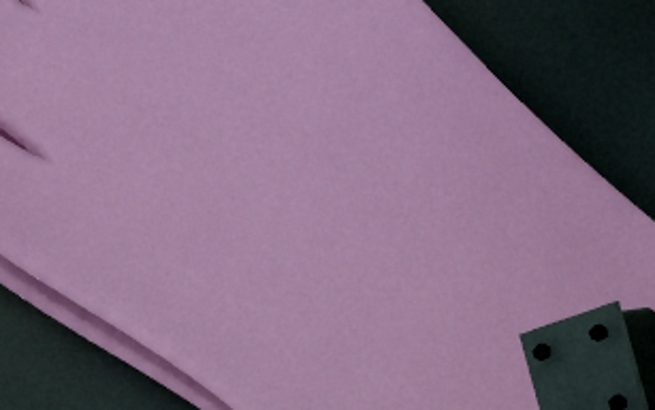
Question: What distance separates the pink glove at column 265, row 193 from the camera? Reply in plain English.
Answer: I'd say 1.25 metres.

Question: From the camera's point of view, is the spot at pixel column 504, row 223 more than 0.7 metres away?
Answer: yep

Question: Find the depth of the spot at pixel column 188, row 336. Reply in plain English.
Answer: 1.22 metres, roughly.

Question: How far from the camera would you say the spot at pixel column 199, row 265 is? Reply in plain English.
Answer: I'd say 1.23 metres.

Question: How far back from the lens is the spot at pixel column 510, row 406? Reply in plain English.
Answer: The spot at pixel column 510, row 406 sits about 1.22 metres away.

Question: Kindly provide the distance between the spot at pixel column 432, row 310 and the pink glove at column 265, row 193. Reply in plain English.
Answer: Approximately 0.05 metres.

